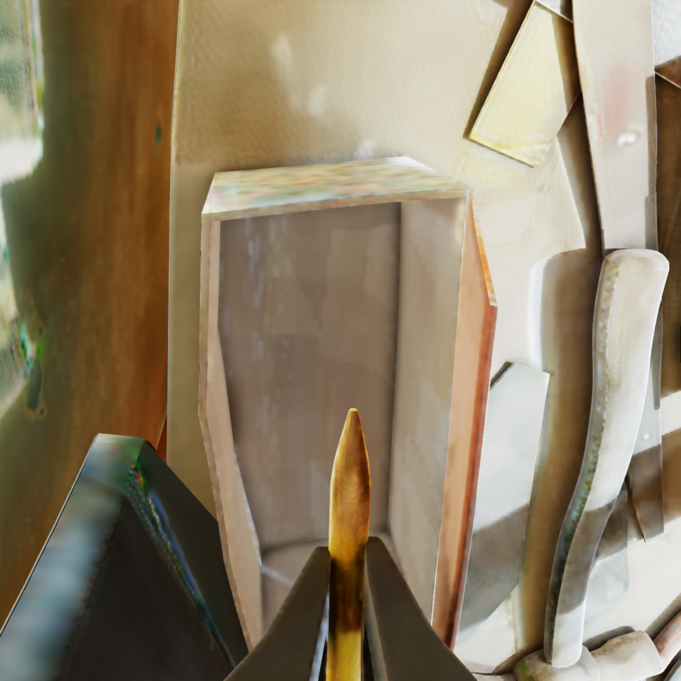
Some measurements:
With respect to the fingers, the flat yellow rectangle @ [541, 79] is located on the right.
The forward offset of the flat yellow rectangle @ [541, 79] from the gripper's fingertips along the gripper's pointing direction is 4.5 inches.
